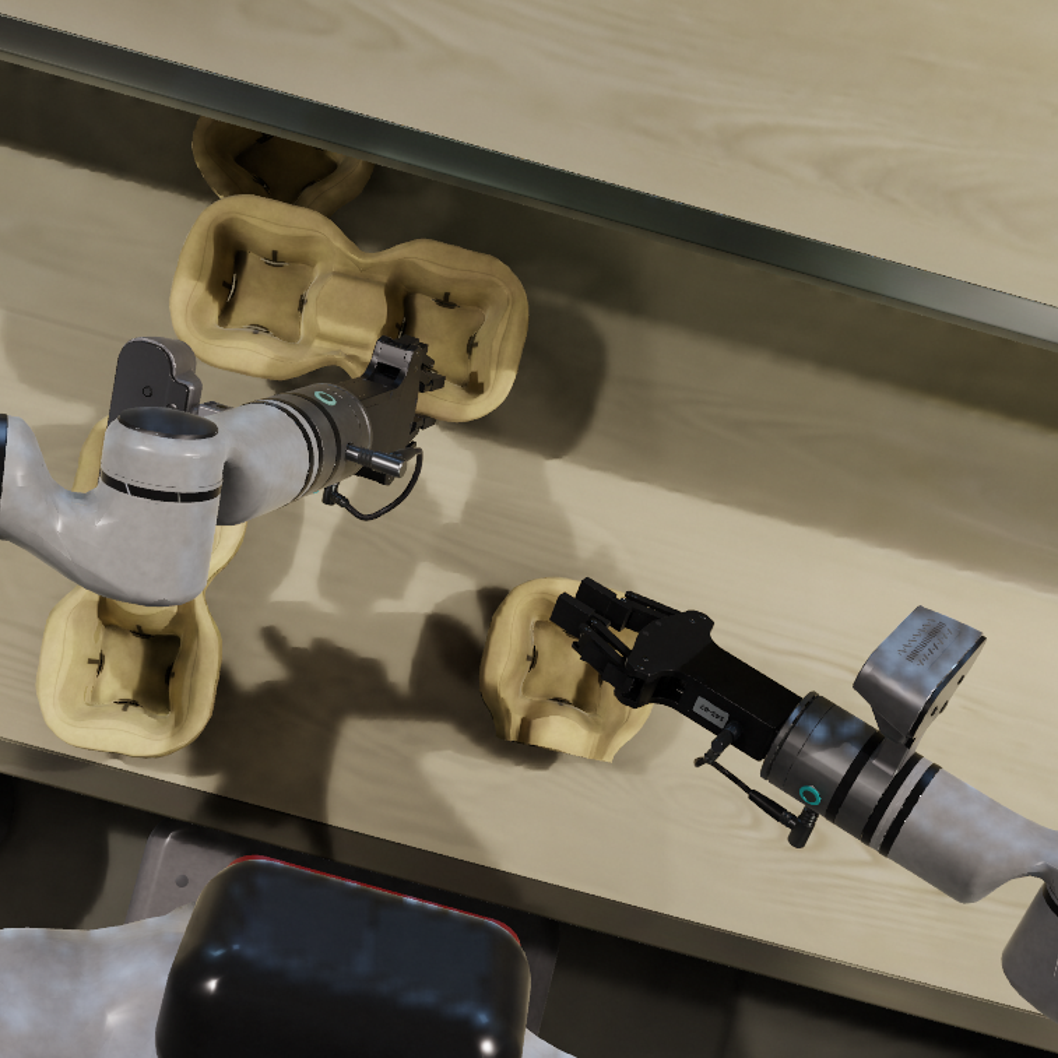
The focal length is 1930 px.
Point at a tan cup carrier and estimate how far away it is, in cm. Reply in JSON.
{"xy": [250, 234], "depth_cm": 122.1}
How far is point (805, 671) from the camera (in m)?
1.31
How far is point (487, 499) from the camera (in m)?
1.31
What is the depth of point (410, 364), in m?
1.14
